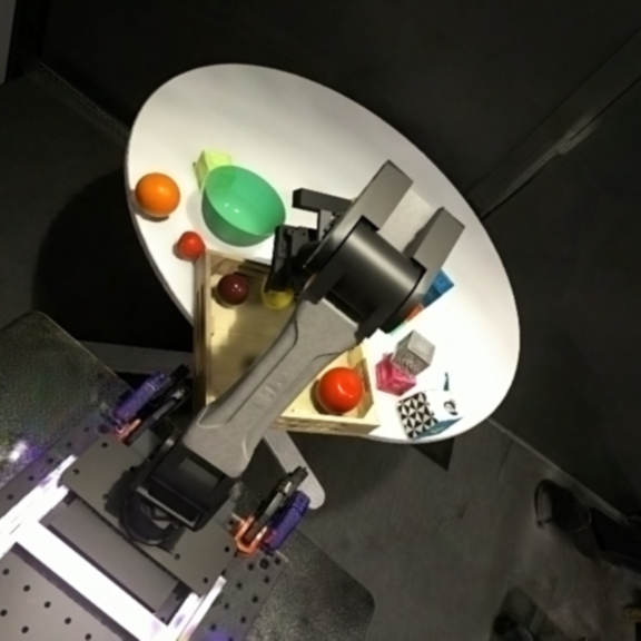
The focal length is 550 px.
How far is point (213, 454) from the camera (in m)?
0.502
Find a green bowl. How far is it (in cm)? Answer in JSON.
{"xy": [250, 210], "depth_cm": 104.1}
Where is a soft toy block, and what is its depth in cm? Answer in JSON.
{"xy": [425, 413], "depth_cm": 96.4}
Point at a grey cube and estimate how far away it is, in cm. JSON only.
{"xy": [412, 348], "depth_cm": 97.0}
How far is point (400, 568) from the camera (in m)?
1.715
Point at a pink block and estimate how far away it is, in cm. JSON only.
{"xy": [402, 383], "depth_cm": 100.7}
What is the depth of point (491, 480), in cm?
215.8
